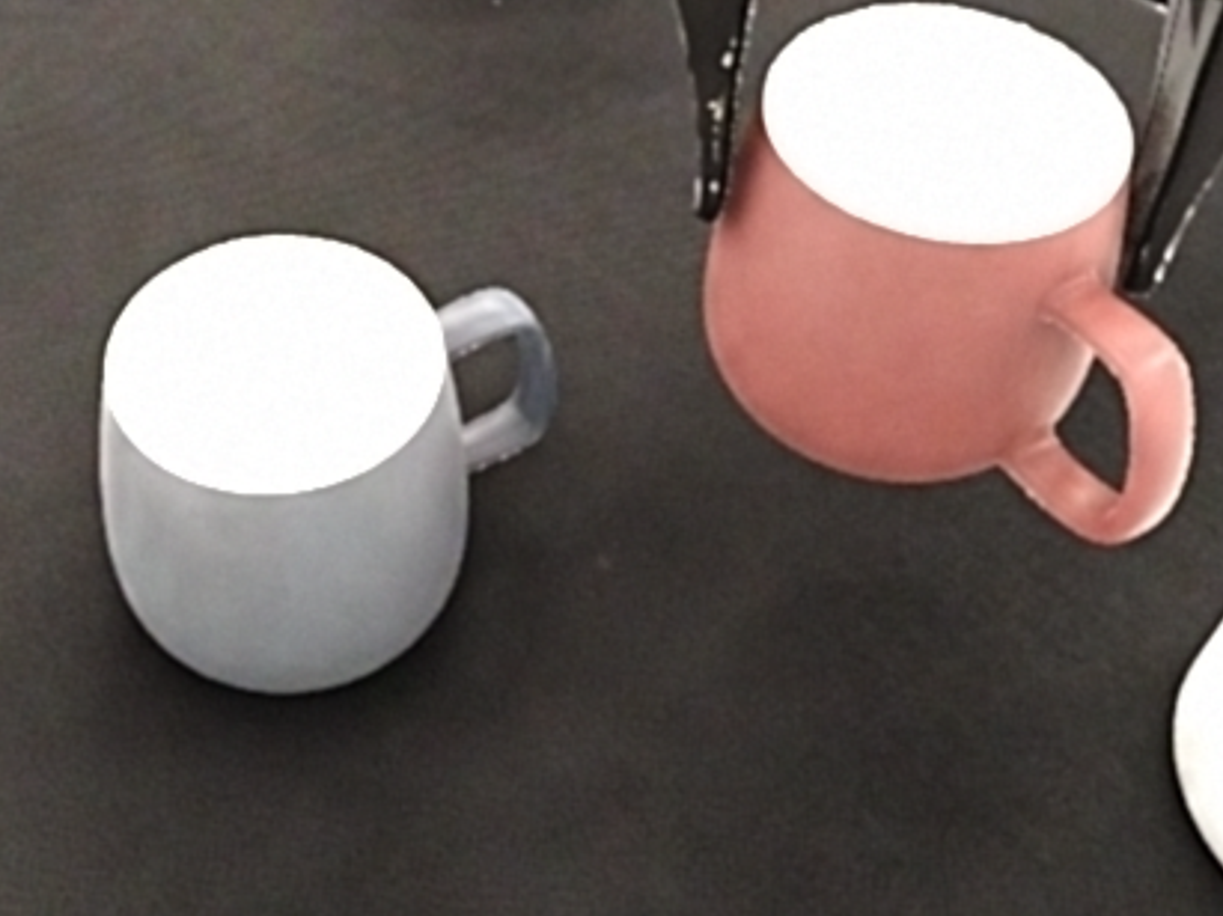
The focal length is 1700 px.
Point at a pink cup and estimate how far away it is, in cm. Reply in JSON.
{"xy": [950, 159], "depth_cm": 43.7}
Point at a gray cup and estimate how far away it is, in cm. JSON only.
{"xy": [331, 548], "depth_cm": 38.4}
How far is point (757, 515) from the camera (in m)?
0.470
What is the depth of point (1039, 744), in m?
0.419
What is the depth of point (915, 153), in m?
0.440
